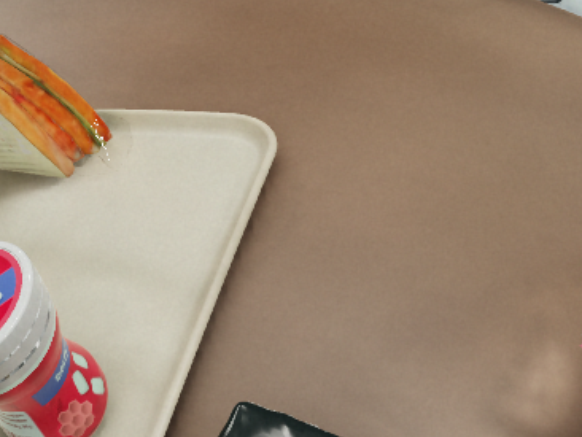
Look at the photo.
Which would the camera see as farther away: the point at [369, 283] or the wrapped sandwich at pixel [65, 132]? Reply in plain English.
As for the point at [369, 283] and the wrapped sandwich at pixel [65, 132], the farther away is the wrapped sandwich at pixel [65, 132].

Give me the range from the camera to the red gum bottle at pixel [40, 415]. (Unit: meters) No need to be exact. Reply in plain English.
Seen from the camera, the red gum bottle at pixel [40, 415] lies at a depth of 0.17 meters.

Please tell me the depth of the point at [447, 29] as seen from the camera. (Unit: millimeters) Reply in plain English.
The point at [447, 29] appears at a camera distance of 449 millimeters.

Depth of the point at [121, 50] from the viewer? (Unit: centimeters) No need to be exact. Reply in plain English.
The point at [121, 50] is at a depth of 46 centimeters.

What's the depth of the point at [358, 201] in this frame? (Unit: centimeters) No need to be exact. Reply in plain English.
The point at [358, 201] is at a depth of 29 centimeters.

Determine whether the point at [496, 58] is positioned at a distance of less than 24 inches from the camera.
Yes

